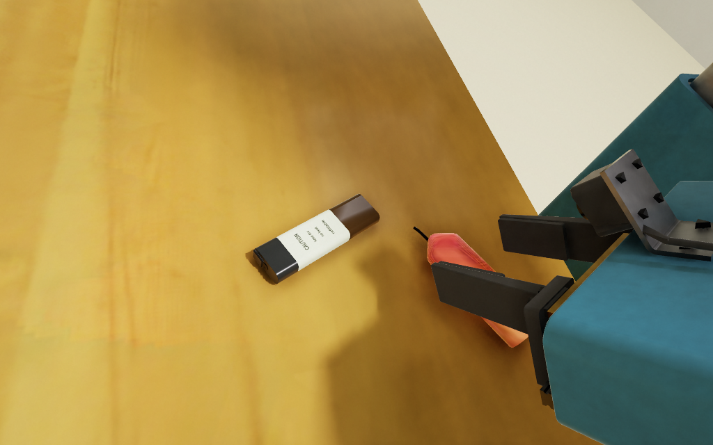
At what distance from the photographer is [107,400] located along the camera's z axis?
187 mm

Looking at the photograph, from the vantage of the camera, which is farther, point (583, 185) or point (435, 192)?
point (435, 192)

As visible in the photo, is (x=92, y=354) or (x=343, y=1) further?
(x=343, y=1)

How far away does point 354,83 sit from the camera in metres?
0.37

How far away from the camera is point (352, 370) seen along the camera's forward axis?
221mm

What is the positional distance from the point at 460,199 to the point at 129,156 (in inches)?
9.22

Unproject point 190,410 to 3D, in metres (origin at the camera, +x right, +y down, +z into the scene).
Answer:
(-0.078, 0.088, 0.192)

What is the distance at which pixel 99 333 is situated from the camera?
0.663 feet

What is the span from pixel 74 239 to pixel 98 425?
0.10 metres

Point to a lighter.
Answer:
[357,209]

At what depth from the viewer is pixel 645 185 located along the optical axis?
165 mm

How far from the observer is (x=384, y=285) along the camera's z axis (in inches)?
10.09

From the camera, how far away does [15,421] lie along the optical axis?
17.5cm

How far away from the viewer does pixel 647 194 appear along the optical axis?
163mm

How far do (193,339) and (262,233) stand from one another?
7.5cm

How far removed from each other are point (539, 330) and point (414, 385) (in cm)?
9.4

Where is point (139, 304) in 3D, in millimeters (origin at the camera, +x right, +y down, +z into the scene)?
(-113, 43, 214)
